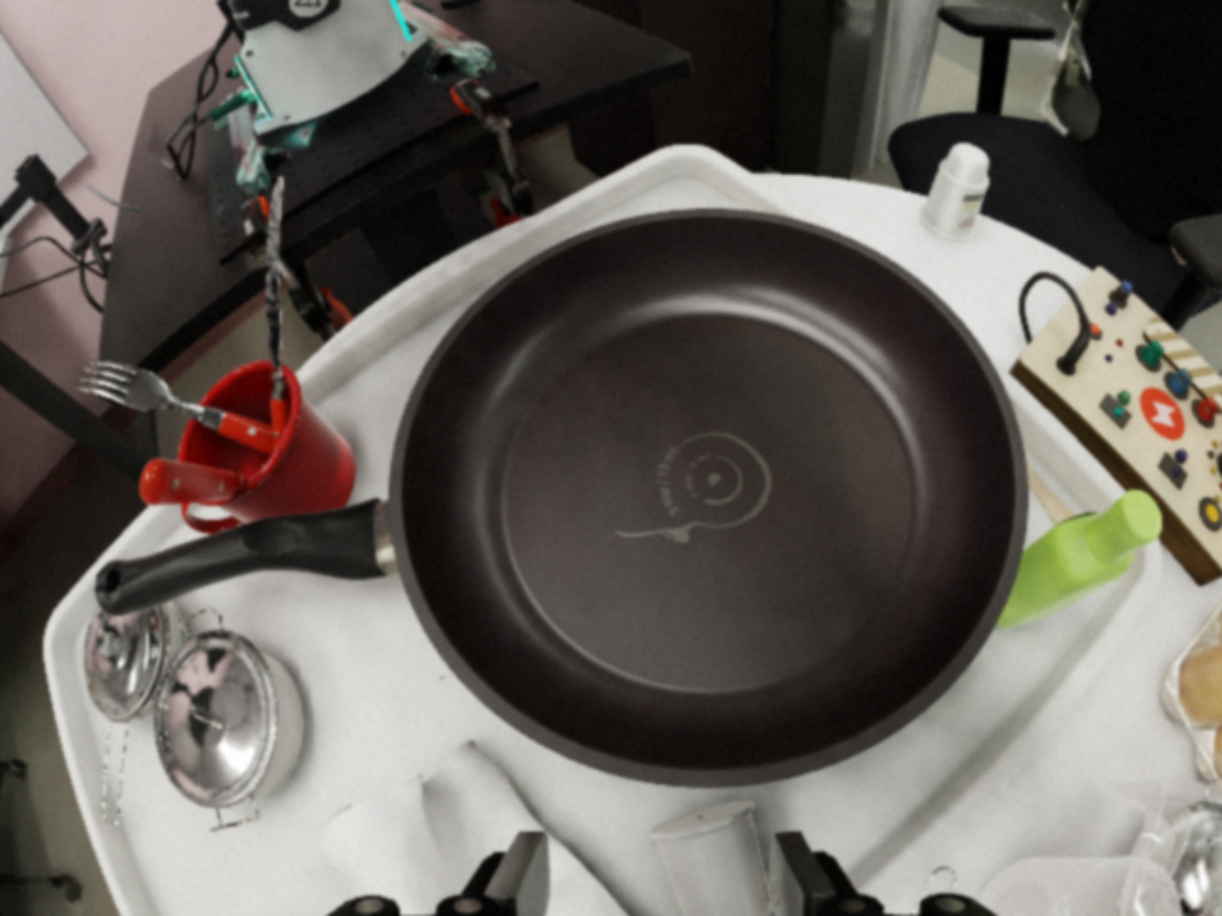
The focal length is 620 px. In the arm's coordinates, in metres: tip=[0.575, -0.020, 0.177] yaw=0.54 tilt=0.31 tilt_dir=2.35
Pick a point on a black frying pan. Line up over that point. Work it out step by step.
Black frying pan: at (620, 464)
Where the gripper would land: (680, 815)
Offset right in the picture ≈ -0.031 m
Offset up in the picture ≈ 0.181 m
Picture right, in the arm's axes = (cos(yaw), sin(yaw)) = (cos(0.54), sin(0.54)) = (0.858, 0.514)
Picture up, in the arm's axes = (-sin(yaw), cos(yaw)) = (-0.514, 0.858)
Move = offset right × picture right + offset up × picture up = -0.031 × (0.858, 0.514) + 0.181 × (-0.514, 0.858) = (-0.120, 0.139) m
Target = tip + move = (0.575, -0.020) + (-0.120, 0.139) = (0.455, 0.119) m
Length of the move = √((-0.120)² + 0.139²) = 0.184 m
Lined up already (within 0.02 m)? 0.184 ≥ 0.02, so no
